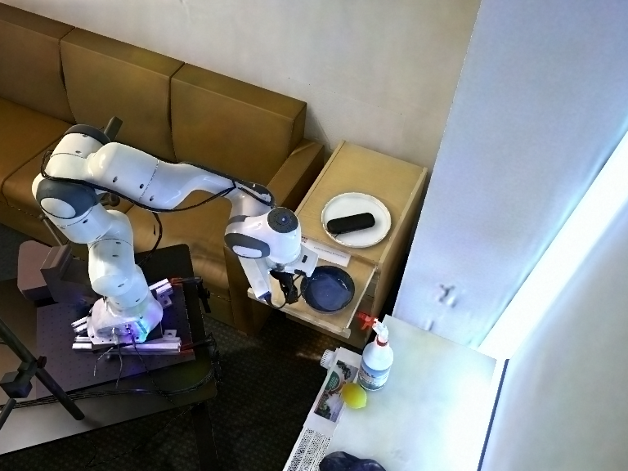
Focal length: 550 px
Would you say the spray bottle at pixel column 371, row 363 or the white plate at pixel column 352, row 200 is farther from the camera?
the white plate
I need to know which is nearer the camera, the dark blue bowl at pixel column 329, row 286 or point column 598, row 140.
point column 598, row 140
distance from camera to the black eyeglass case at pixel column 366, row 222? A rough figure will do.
about 205 cm
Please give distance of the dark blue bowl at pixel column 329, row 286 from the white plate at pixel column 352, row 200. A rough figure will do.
about 40 cm
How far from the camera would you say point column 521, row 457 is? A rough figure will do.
about 110 cm
